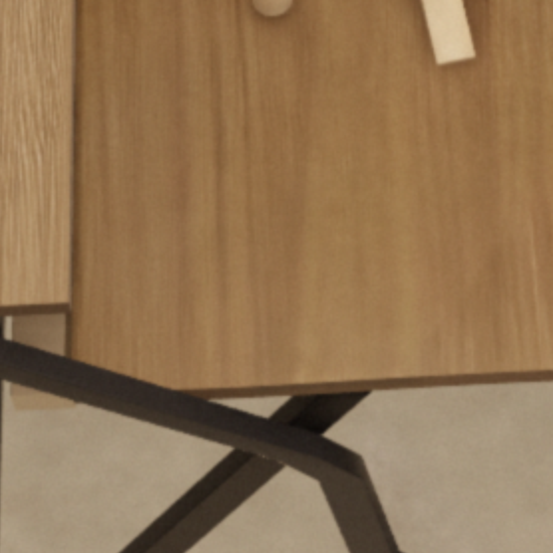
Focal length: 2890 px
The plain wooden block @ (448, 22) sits 2.11 metres from the camera.
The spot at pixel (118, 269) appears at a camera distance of 2.04 metres.
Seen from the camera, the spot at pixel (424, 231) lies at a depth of 2.04 metres.
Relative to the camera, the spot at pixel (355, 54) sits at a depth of 2.11 metres.
